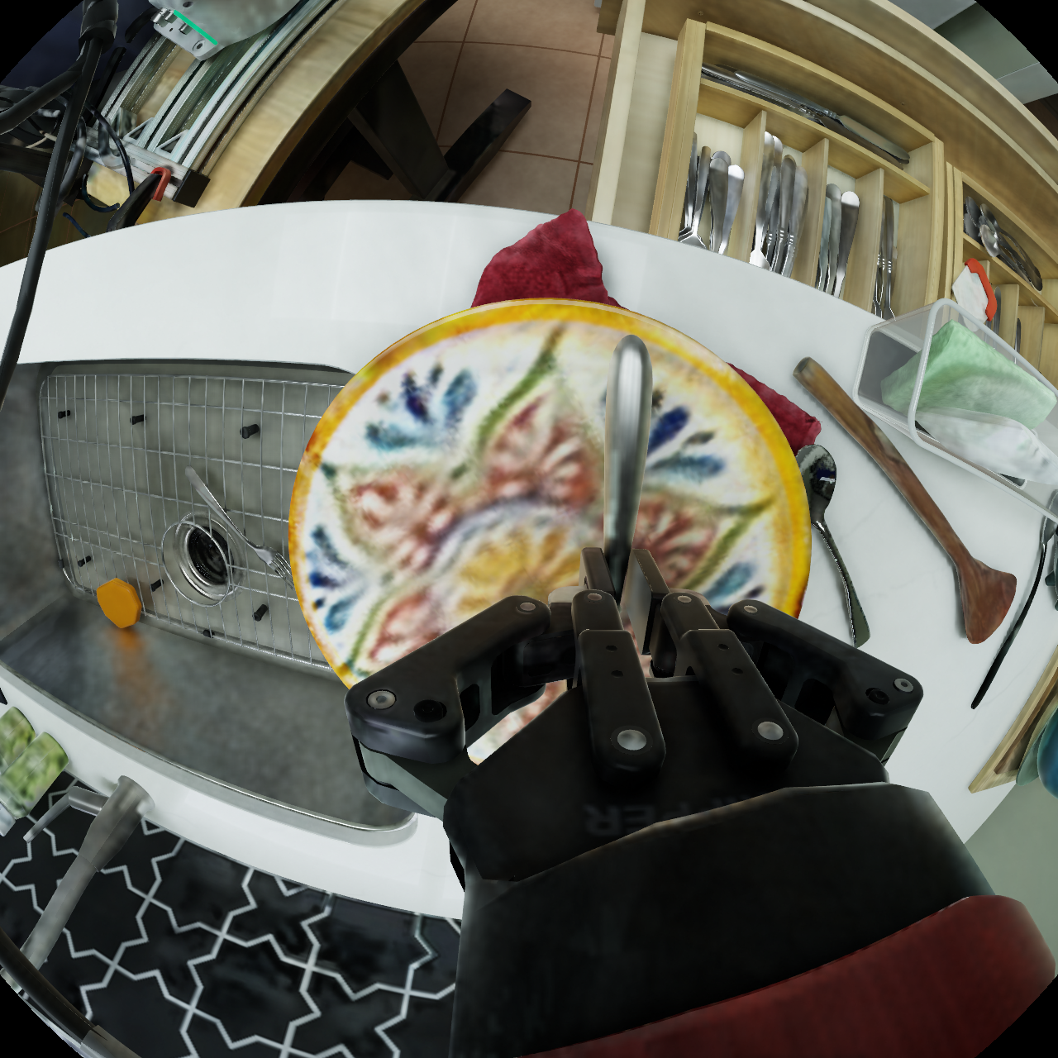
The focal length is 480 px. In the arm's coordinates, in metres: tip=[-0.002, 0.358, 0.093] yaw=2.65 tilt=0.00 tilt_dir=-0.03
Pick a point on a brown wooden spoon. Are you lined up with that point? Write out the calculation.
Brown wooden spoon: pixel (978, 582)
Going straight down, the gripper lands at: (595, 519)
Gap right in the picture ≈ 0.309 m
Gap up in the picture ≈ -0.037 m
Picture right, in the arm's axes = (cos(yaw), sin(yaw)) = (cos(2.65), sin(2.65)) = (-0.882, 0.472)
Picture up, in the arm's axes = (-sin(yaw), cos(yaw)) = (-0.472, -0.882)
Move = gap right × picture right + gap up × picture up = 0.309 × (-0.882, 0.472) + (-0.037) × (-0.472, -0.882) = (-0.255, 0.178) m
Goal = tip + move = (-0.002, 0.358) + (-0.255, 0.178) = (-0.257, 0.536) m
Distance to move = √((-0.255)² + 0.178²) = 0.311 m
Lined up (within 0.02 m)? 0.311 ≥ 0.02, so no
